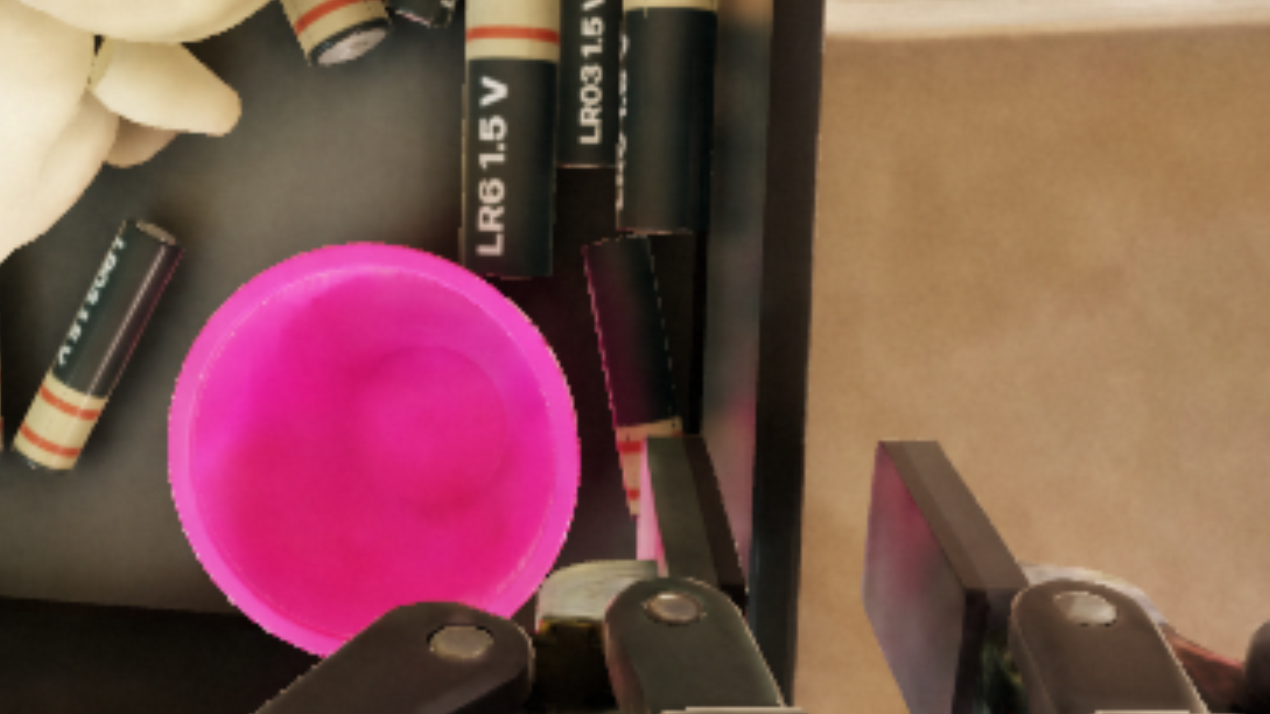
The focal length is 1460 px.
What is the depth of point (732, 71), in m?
0.20
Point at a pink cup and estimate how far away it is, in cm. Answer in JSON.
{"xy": [358, 435], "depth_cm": 23.6}
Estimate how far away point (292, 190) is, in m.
0.24
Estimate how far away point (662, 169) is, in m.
0.21
